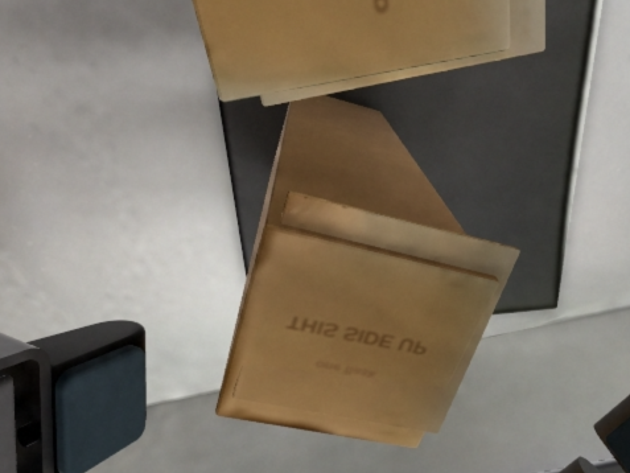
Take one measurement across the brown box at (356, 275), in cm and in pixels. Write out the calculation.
True span ~ 6.5 cm
Edge pixels: (252, 251), (495, 307)
Apparent span = sqrt((495 - 252)**2 + (307 - 251)**2) = 249 px
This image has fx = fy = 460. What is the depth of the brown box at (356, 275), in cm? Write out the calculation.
Depth = focal length * true span / apparent span = 460 * 6.5 / 249 = 12.0 cm
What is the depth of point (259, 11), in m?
0.089
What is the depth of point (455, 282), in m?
0.117
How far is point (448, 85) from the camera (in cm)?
31.1
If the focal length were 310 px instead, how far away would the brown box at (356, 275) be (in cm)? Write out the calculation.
Depth = focal length * true span / apparent span = 310 * 6.5 / 249 = 8.1 cm
